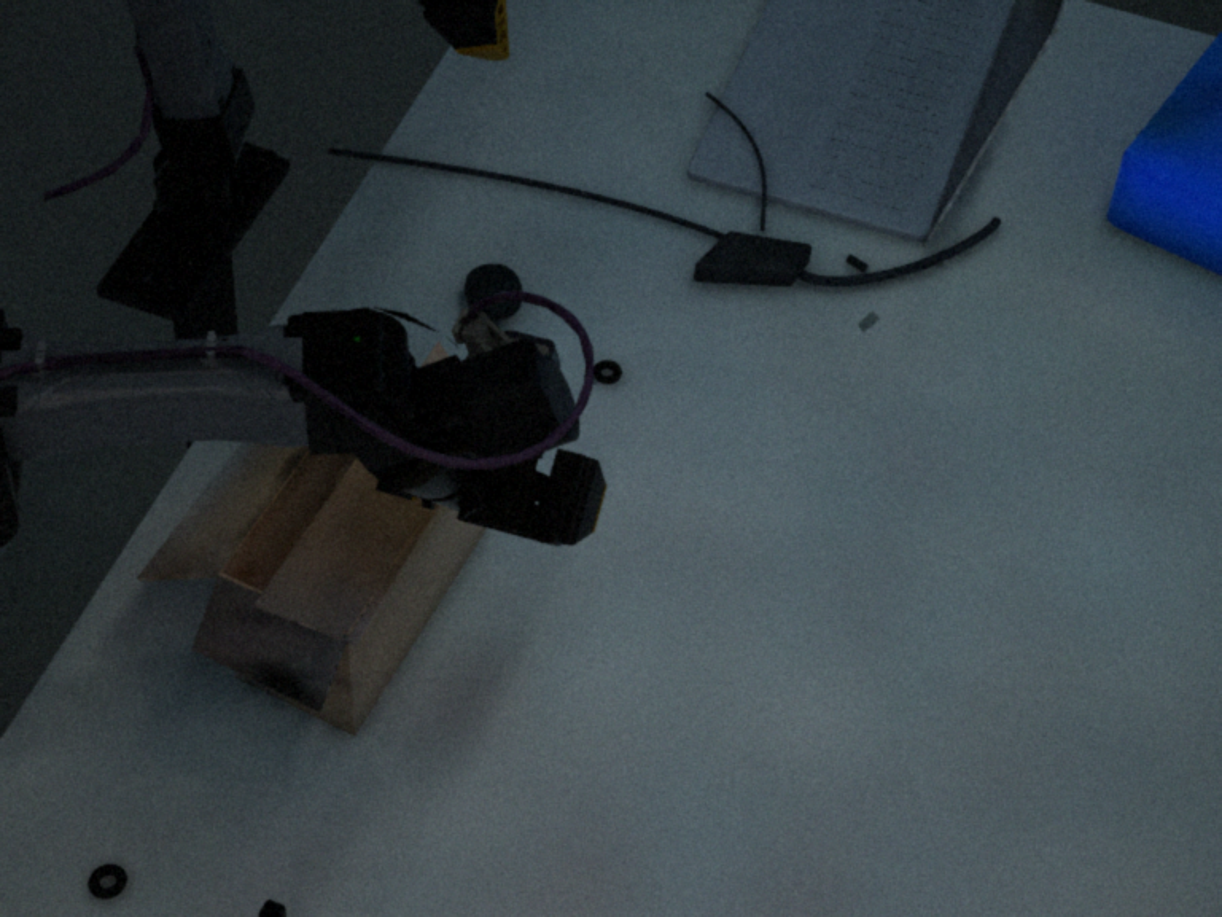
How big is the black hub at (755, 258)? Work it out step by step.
True span ≈ 9.6 cm
Edges: (703, 256), (809, 261)
Span in the image = √((809 − 703)² + (261 − 256)²) = 106 px
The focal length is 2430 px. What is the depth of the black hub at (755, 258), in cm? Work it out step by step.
Depth = focal length × true span ÷ span in the image = 2430 × 9.6 ÷ 106 = 220.1 cm
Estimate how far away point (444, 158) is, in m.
2.209
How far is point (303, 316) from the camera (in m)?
1.475
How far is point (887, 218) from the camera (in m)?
2.175
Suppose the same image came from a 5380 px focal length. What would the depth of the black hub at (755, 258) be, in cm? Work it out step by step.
Depth = focal length × true span ÷ span in the image = 5380 × 9.6 ÷ 106 = 487.2 cm
